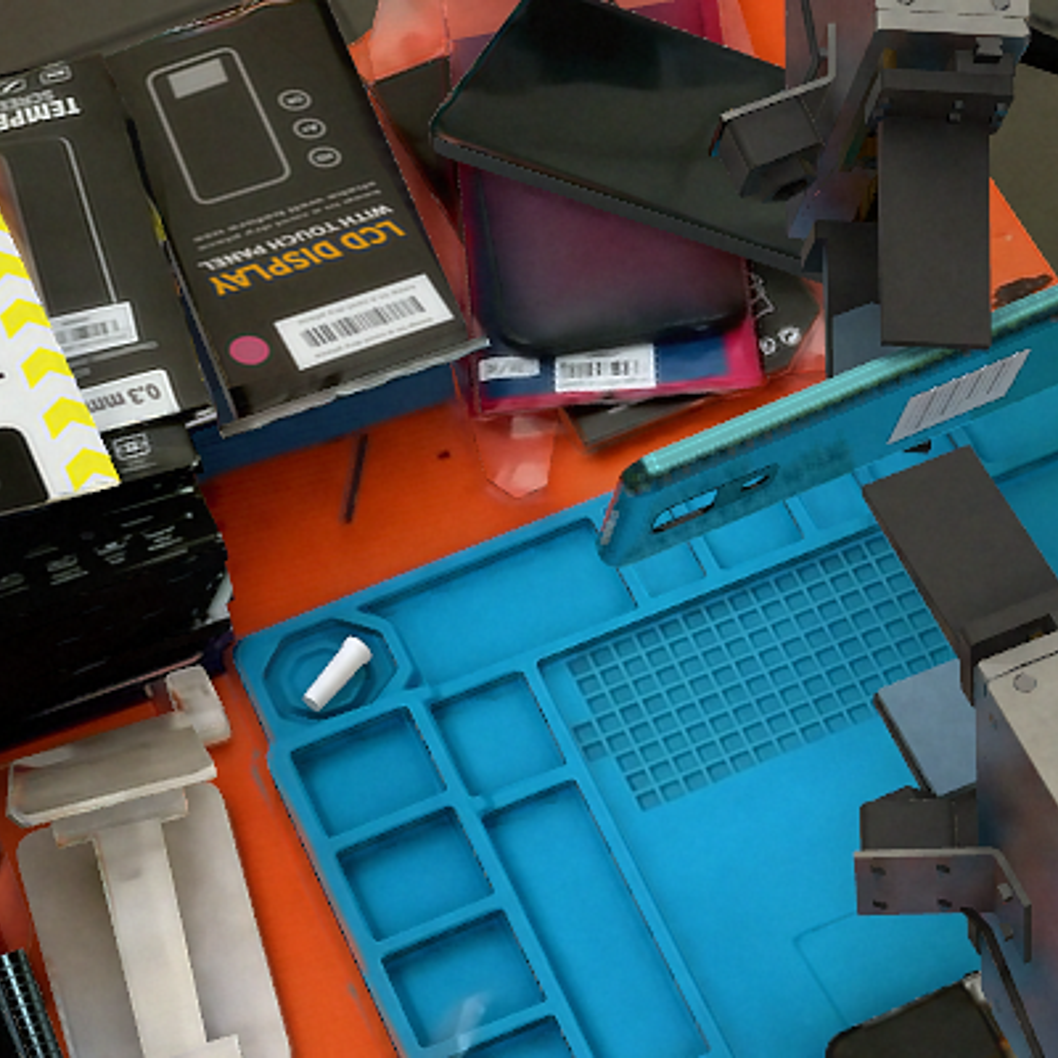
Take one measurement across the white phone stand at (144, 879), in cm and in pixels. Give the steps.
Actual size ~ 6.6 cm
Edges: (29, 901), (240, 862)
Size in the image = sqrt((240 - 29)**2 + (901 - 862)**2) = 215 px
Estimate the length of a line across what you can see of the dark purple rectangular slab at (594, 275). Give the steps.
Actual size ~ 9.5 cm
Edges: (468, 288), (750, 260)
Size in the image = sqrt((750 - 468)**2 + (288 - 260)**2) = 283 px
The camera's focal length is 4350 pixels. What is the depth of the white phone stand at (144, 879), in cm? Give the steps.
Distance from the camera = focal length * actual size / size in the image = 4350 * 6.6 / 215 = 133.5 cm
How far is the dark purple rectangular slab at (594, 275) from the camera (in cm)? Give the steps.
Distance from the camera = focal length * actual size / size in the image = 4350 * 9.5 / 283 = 146.0 cm
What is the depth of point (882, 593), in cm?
138.7
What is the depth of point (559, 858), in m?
1.338
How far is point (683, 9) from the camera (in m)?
1.536
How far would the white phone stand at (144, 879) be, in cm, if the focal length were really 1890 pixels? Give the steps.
Distance from the camera = focal length * actual size / size in the image = 1890 * 6.6 / 215 = 58.0 cm
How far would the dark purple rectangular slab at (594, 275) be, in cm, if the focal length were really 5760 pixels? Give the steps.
Distance from the camera = focal length * actual size / size in the image = 5760 * 9.5 / 283 = 193.4 cm
